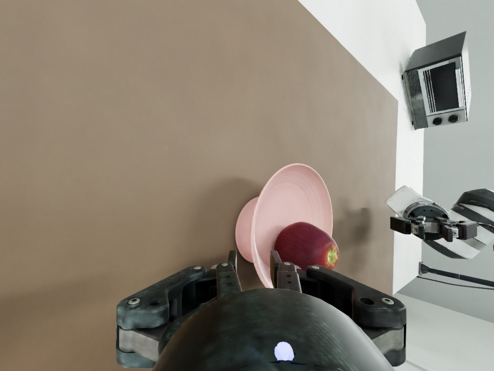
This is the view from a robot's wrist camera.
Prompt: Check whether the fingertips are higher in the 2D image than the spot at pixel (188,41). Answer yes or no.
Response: No.

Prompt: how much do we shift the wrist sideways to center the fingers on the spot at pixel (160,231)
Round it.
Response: It's 12 centimeters left.

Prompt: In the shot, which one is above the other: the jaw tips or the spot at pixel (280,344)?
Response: In the shot, the jaw tips are above the spot at pixel (280,344).

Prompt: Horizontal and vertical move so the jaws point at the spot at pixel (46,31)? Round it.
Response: 20 centimeters left and 22 centimeters up to line up with the spot at pixel (46,31).

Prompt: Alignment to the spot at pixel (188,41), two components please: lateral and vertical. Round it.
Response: Move the gripper 9 centimeters left and 27 centimeters up.

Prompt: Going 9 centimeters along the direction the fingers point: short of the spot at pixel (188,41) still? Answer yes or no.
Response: yes

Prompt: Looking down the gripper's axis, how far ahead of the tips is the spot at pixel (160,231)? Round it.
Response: That'd be 9 centimeters.

